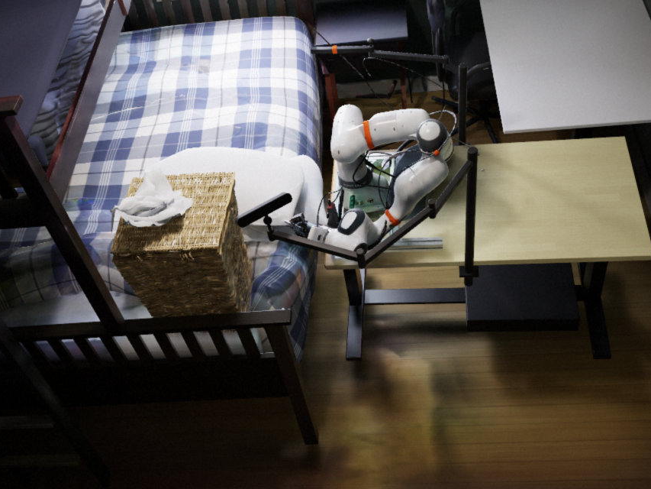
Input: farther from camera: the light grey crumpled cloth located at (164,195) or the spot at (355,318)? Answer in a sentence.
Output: In this photo, of the light grey crumpled cloth located at (164,195) and the spot at (355,318), the more distant one is the spot at (355,318).
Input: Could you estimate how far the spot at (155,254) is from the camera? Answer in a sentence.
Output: The spot at (155,254) has a depth from the camera of 249 cm.
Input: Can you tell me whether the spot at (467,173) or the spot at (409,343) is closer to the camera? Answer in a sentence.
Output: In the depth comparison of the spot at (467,173) and the spot at (409,343), the closer one is the spot at (467,173).
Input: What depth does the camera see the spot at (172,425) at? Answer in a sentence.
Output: The camera sees the spot at (172,425) at a depth of 345 cm.
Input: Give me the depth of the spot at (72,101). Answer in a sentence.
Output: From the lens, the spot at (72,101) is about 253 cm away.
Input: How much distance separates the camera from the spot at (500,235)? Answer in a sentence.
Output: The distance from the camera to the spot at (500,235) is 295 cm.
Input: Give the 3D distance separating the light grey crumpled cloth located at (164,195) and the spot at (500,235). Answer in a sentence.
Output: The light grey crumpled cloth located at (164,195) and the spot at (500,235) are 124 cm apart.
